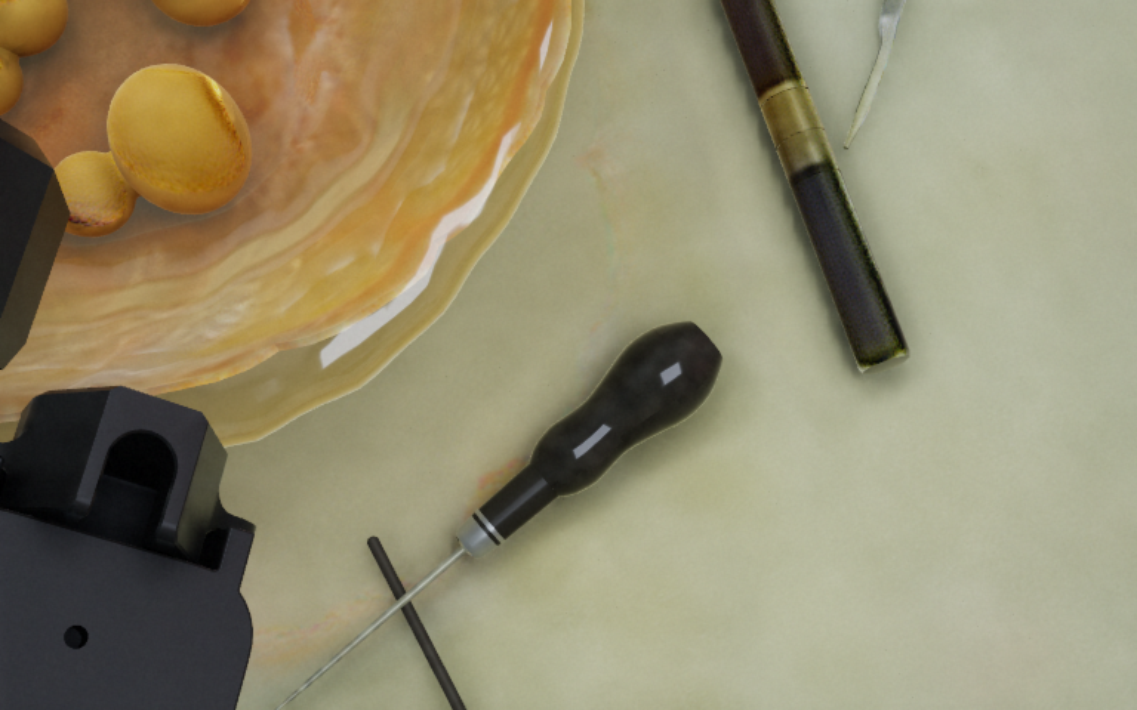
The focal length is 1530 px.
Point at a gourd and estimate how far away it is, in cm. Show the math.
Location: (196, 150)
Endpoints: (56, 166), (247, 124)
Size in pixels = √((247 - 56)² + (166 - 124)²) = 196 px
Real size ≈ 4.6 cm
Distance = focal length · real size / size in pixels = 1530 · 4.6 / 196 = 35.9 cm
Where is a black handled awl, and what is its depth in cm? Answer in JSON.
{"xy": [573, 454], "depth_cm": 34.7}
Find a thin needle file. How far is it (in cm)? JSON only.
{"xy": [886, 19], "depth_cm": 38.6}
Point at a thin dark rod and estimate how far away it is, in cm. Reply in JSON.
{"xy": [409, 608], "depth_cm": 35.3}
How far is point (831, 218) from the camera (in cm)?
36.3
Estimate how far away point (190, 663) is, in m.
0.21
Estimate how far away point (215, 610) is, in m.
0.22
